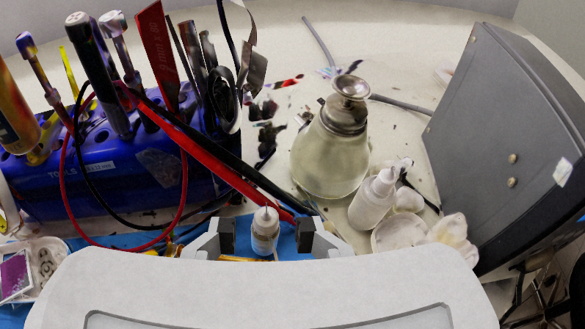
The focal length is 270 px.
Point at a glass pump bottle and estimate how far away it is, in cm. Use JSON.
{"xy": [341, 172], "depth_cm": 23.0}
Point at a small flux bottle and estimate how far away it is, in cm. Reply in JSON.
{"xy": [258, 244], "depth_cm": 19.4}
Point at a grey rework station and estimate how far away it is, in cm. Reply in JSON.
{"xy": [490, 113], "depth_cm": 17.3}
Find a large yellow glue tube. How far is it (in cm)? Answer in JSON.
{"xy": [12, 110], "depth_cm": 12.0}
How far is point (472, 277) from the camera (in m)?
0.082
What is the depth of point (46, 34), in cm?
53.8
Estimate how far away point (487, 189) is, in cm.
16.6
